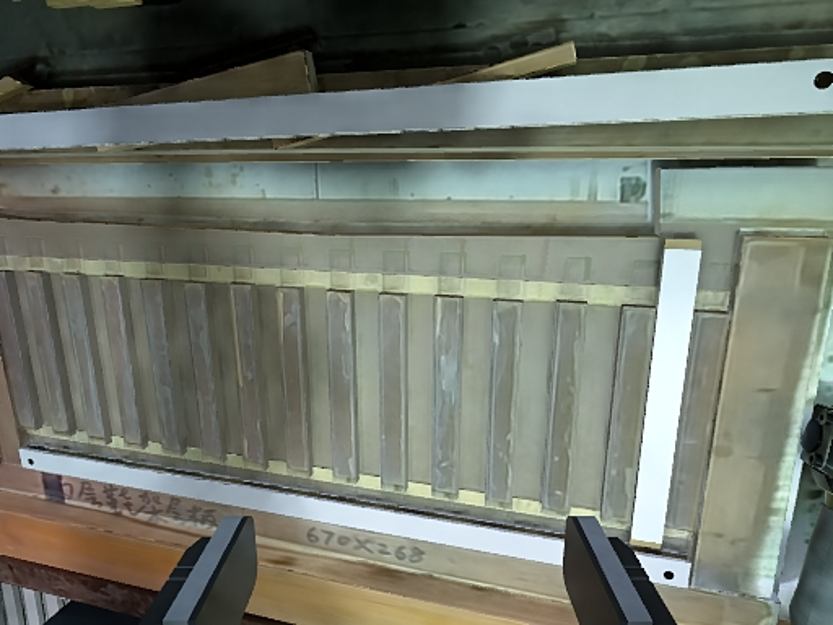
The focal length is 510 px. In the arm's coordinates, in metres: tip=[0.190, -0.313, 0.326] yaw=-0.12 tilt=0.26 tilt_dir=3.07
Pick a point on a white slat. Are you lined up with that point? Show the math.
White slat: pixel (672, 314)
Spot straight below the gripper: (502, 314)
Error right in the picture ≈ 0.118 m
Error up in the picture ≈ 0.008 m
Picture right, in the arm's axes = (cos(yaw), sin(yaw)) = (cos(-0.12), sin(-0.12)) = (0.993, -0.120)
Picture up, in the arm's axes = (-sin(yaw), cos(yaw)) = (0.120, 0.993)
Move = error right · picture right + error up · picture up = 0.118 · (0.993, -0.120) + 0.008 · (0.120, 0.993) = (0.118, -0.006) m
New position = tip + move = (0.190, -0.313) + (0.118, -0.006) = (0.308, -0.319) m
Distance to move = √(0.118² + (-0.006)²) = 0.118 m
Lined up (within 0.02 m)? 0.118 ≥ 0.02, so no
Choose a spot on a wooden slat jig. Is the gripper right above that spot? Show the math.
Wooden slat jig: pixel (555, 355)
Spot straight below the gripper: (502, 314)
Error right in the picture ≈ 0.042 m
Error up in the picture ≈ -0.029 m
Picture right, in the arm's axes = (cos(yaw), sin(yaw)) = (cos(-0.12), sin(-0.12)) = (0.993, -0.120)
Picture up, in the arm's axes = (-sin(yaw), cos(yaw)) = (0.120, 0.993)
Move = error right · picture right + error up · picture up = 0.042 · (0.993, -0.120) + (-0.029) · (0.120, 0.993) = (0.038, -0.034) m
New position = tip + move = (0.190, -0.313) + (0.038, -0.034) = (0.228, -0.347) m
Distance to move = √(0.038² + (-0.034)²) = 0.051 m
Lined up (within 0.02 m)? 0.051 ≥ 0.02, so no
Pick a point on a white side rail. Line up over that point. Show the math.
White side rail: pixel (319, 109)
Spot straight below the gripper: (502, 314)
Error right in the picture ≈ -0.105 m
Error up in the picture ≈ 0.137 m
Picture right, in the arm's axes = (cos(yaw), sin(yaw)) = (cos(-0.12), sin(-0.12)) = (0.993, -0.120)
Picture up, in the arm's axes = (-sin(yaw), cos(yaw)) = (0.120, 0.993)
Move = error right · picture right + error up · picture up = -0.105 · (0.993, -0.120) + 0.137 · (0.120, 0.993) = (-0.088, 0.149) m
New position = tip + move = (0.190, -0.313) + (-0.088, 0.149) = (0.102, -0.164) m
Distance to move = √((-0.088)² + 0.149²) = 0.173 m
Lined up before moving (within 0.02 m)? 0.173 ≥ 0.02, so no
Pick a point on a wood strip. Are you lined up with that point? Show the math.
Wood strip: pixel (12, 87)
Spot straight below the gripper: (502, 314)
Error right in the picture ≈ -0.358 m
Error up in the picture ≈ 0.163 m
Picture right, in the arm's axes = (cos(yaw), sin(yaw)) = (cos(-0.12), sin(-0.12)) = (0.993, -0.120)
Picture up, in the arm's axes = (-sin(yaw), cos(yaw)) = (0.120, 0.993)
Move = error right · picture right + error up · picture up = -0.358 · (0.993, -0.120) + 0.163 · (0.120, 0.993) = (-0.336, 0.205) m
New position = tip + move = (0.190, -0.313) + (-0.336, 0.205) = (-0.146, -0.108) m
Distance to move = √((-0.336)² + 0.205²) = 0.394 m
Lined up (within 0.02 m)? 0.394 ≥ 0.02, so no
